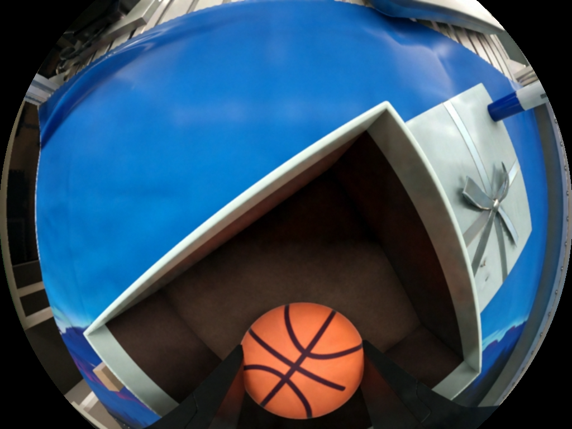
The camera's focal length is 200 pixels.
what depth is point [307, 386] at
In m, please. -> Estimated at 0.049 m.
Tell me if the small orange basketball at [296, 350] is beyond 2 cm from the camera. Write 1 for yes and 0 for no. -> 1
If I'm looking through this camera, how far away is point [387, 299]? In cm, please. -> Roughly 11.3 cm from the viewpoint.
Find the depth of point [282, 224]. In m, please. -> It's about 0.111 m away.
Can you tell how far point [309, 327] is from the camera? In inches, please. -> Depth: 2.6 in.
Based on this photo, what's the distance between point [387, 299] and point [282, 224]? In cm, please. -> Best guess: 8.7 cm.
